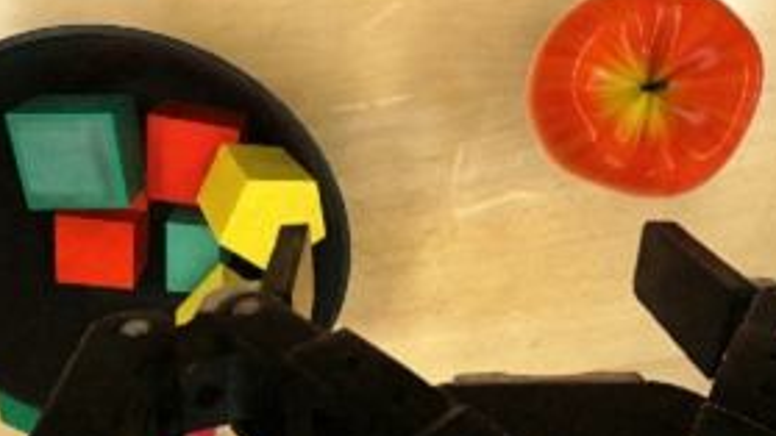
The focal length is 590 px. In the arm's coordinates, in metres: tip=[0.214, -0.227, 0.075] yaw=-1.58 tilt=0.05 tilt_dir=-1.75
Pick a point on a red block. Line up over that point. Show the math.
Red block: pixel (176, 154)
Where the gripper would land: (407, 127)
Gap right in the picture: about -0.100 m
Gap up in the picture: about -0.001 m
Picture right, in the arm's axes = (cos(yaw), sin(yaw)) = (cos(-1.58), sin(-1.58)) = (-0.009, -1.000)
Picture up, in the arm's axes = (-sin(yaw), cos(yaw)) = (1.000, -0.009)
Move = gap right * picture right + gap up * picture up = -0.100 * (-0.009, -1.000) + (-0.001) * (1.000, -0.009) = (0.000, 0.100) m
Target = tip + move = (0.214, -0.227) + (0.000, 0.100) = (0.214, -0.127) m
Length of the move = sqrt(0.000^2 + 0.100^2) = 0.100 m
Lined up before the move (within 0.02 m)? 0.100 >= 0.02, so no
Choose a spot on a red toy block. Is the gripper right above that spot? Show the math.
Red toy block: pixel (93, 251)
Where the gripper would land: (407, 127)
Gap right in the picture: about -0.142 m
Gap up in the picture: about -0.044 m
Picture right, in the arm's axes = (cos(yaw), sin(yaw)) = (cos(-1.58), sin(-1.58)) = (-0.009, -1.000)
Picture up, in the arm's axes = (-sin(yaw), cos(yaw)) = (1.000, -0.009)
Move = gap right * picture right + gap up * picture up = -0.142 * (-0.009, -1.000) + (-0.044) * (1.000, -0.009) = (-0.043, 0.142) m
Target = tip + move = (0.214, -0.227) + (-0.043, 0.142) = (0.171, -0.085) m
Length of the move = sqrt((-0.043)^2 + 0.142^2) = 0.148 m
Lined up (within 0.02 m)? 0.148 >= 0.02, so no
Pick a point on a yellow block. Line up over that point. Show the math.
Yellow block: pixel (254, 187)
Where the gripper would land: (407, 127)
Gap right in the picture: about -0.064 m
Gap up in the picture: about -0.002 m
Picture right, in the arm's axes = (cos(yaw), sin(yaw)) = (cos(-1.58), sin(-1.58)) = (-0.009, -1.000)
Picture up, in the arm's axes = (-sin(yaw), cos(yaw)) = (1.000, -0.009)
Move = gap right * picture right + gap up * picture up = -0.064 * (-0.009, -1.000) + (-0.002) * (1.000, -0.009) = (-0.001, 0.064) m
Target = tip + move = (0.214, -0.227) + (-0.001, 0.064) = (0.213, -0.163) m
Length of the move = sqrt((-0.001)^2 + 0.064^2) = 0.064 m
Lined up before the move (within 0.02 m)? 0.064 >= 0.02, so no
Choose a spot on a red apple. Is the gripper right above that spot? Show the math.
Red apple: pixel (604, 112)
Where the gripper would land: (407, 127)
Gap right in the picture: about 0.057 m
Gap up in the picture: about 0.025 m
Picture right, in the arm's axes = (cos(yaw), sin(yaw)) = (cos(-1.58), sin(-1.58)) = (-0.009, -1.000)
Picture up, in the arm's axes = (-sin(yaw), cos(yaw)) = (1.000, -0.009)
Move = gap right * picture right + gap up * picture up = 0.057 * (-0.009, -1.000) + 0.025 * (1.000, -0.009) = (0.024, -0.057) m
Target = tip + move = (0.214, -0.227) + (0.024, -0.057) = (0.238, -0.284) m
Length of the move = sqrt(0.024^2 + (-0.057)^2) = 0.062 m
Lined up (within 0.02 m)? 0.062 >= 0.02, so no
